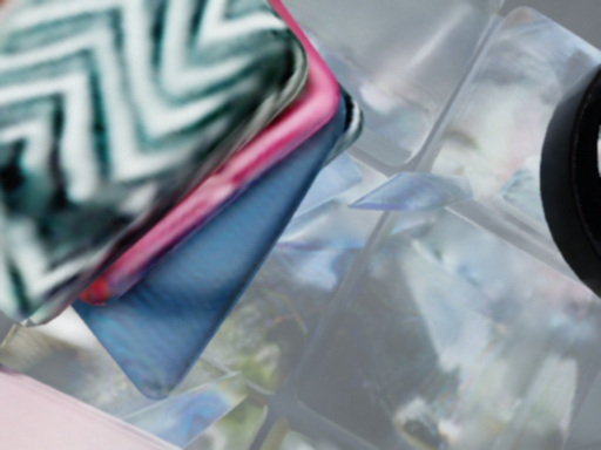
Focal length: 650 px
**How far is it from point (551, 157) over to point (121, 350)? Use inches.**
9.1

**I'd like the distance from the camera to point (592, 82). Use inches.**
12.6

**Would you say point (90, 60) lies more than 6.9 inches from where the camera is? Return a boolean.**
True

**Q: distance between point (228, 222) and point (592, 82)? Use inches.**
7.5

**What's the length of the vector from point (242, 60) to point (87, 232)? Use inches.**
3.6

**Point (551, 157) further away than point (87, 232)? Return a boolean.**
True

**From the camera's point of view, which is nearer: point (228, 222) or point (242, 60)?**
point (242, 60)

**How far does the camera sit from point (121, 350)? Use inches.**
11.5

